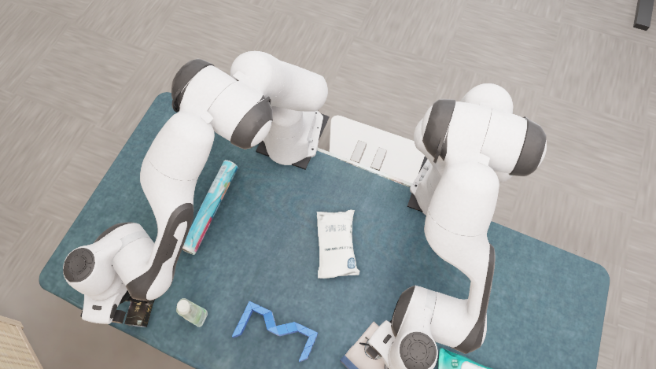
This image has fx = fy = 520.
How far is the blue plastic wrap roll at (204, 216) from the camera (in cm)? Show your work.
Physical span: about 29.9 cm
Opposite edges: (187, 252), (232, 162)
Apparent span = sqrt((232 - 187)^2 + (252 - 162)^2) = 101 px
Depth = focal length * physical span / apparent span = 520 * 29.9 / 101 = 153.9 cm
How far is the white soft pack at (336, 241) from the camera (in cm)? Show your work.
Physical span: about 18.4 cm
Opposite edges: (335, 212), (338, 276)
Apparent span = sqrt((338 - 335)^2 + (276 - 212)^2) = 64 px
Depth = focal length * physical span / apparent span = 520 * 18.4 / 64 = 149.5 cm
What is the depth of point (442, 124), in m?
0.909
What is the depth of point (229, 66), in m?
2.721
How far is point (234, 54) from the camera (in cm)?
275.7
